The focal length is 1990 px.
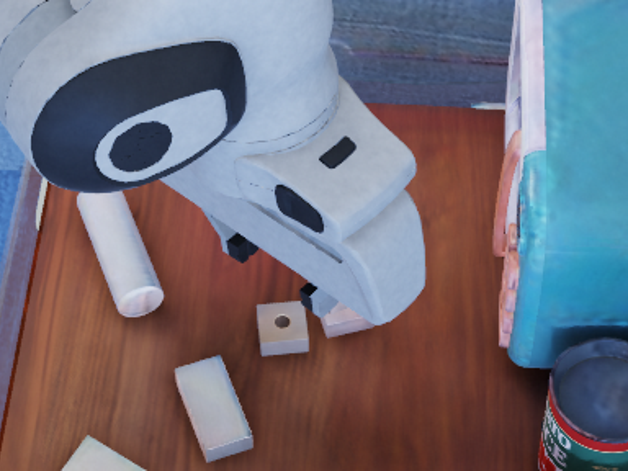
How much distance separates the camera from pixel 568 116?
113.1 cm

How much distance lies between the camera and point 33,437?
3.894ft

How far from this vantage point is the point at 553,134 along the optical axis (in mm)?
1123

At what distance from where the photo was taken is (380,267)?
1.052m

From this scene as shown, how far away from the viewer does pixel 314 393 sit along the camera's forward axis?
1.204m

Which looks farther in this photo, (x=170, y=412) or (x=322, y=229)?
(x=170, y=412)

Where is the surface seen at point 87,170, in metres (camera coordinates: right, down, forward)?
(-0.108, -0.031, 0.954)

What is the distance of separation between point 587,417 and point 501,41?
0.445 metres

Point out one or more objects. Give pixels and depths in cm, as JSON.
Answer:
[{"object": "wooden rectangular block", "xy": [197, 388], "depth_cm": 118.9}, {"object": "tomato sauce can", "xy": [601, 416], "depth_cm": 111.3}, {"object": "long wooden cylinder", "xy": [121, 249], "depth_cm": 123.2}, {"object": "small wooden block", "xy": [285, 326], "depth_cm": 122.9}]

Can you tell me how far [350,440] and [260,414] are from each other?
0.057 metres

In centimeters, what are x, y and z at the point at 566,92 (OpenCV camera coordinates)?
(14.5, -8.2, 114.2)

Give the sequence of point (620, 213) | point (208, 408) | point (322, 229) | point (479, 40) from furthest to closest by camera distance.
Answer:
point (479, 40) > point (208, 408) > point (620, 213) > point (322, 229)

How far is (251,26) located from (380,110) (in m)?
0.385

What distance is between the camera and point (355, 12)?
1.482m

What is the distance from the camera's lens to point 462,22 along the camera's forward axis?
1.476 m

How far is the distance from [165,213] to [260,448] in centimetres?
18.7

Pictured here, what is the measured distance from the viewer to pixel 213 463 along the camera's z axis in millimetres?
1175

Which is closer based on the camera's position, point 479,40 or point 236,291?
point 236,291
